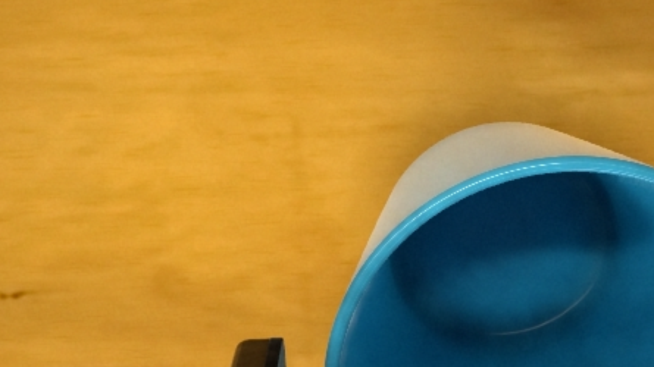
Give me the in-plane correction for aiming the gripper at the point at (22,113). (Unit: metres)
Answer:
I'd say 0.108 m to the left and 0.025 m up.
Does the TCP fall short of the light blue cup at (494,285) after 0.1 m along its heading? (Y/N)
Answer:
N.
The gripper needs to line up with the point at (241,272); what side-to-side move does that take in metres?
Answer:
Best guess: 0.061 m to the left.
Compute the distance along the gripper's forward axis from the finger tips to the point at (22,113). (Unit: metres)
Answer:
Something like 0.075 m.
what depth is the point at (241,272) at
(Unit: metres)
Answer:
0.244 m from the camera.
